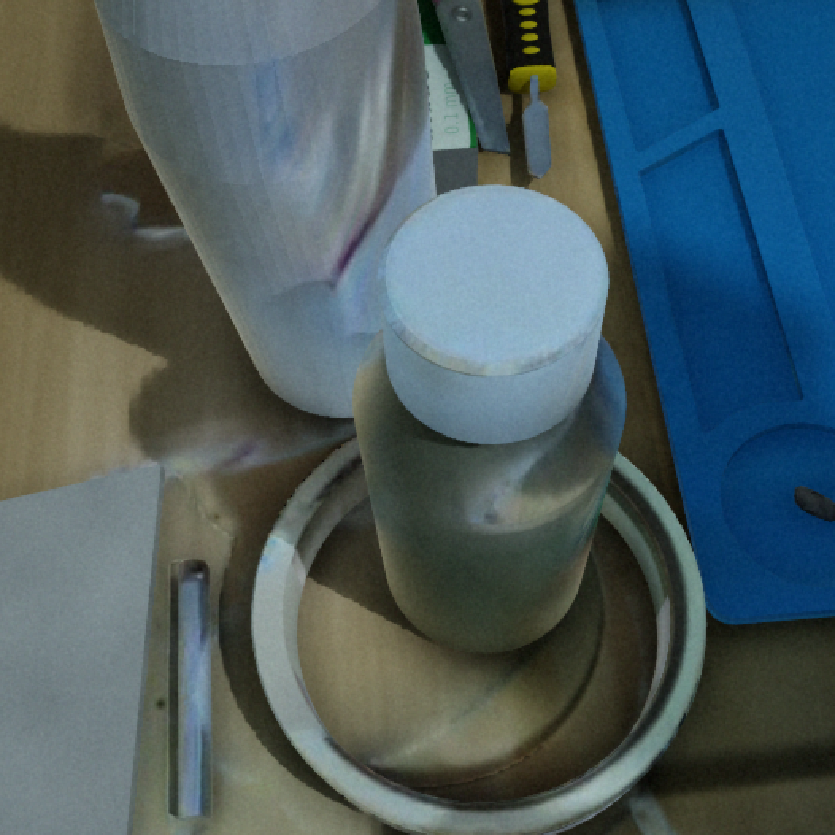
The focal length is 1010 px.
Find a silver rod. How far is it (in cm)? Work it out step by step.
Location: (199, 732)
Edges: (195, 559), (195, 820)
Apparent size = 820 - 559 = 261 px
Actual size ≈ 6.1 cm
Distance = focal length × actual size / apparent size = 1010 × 6.1 / 261 = 23.6 cm
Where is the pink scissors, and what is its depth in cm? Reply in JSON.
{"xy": [461, 10], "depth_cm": 31.9}
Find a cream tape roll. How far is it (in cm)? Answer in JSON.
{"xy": [669, 596], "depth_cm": 22.3}
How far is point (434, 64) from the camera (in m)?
0.322
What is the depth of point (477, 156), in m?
0.304
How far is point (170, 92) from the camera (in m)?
0.170
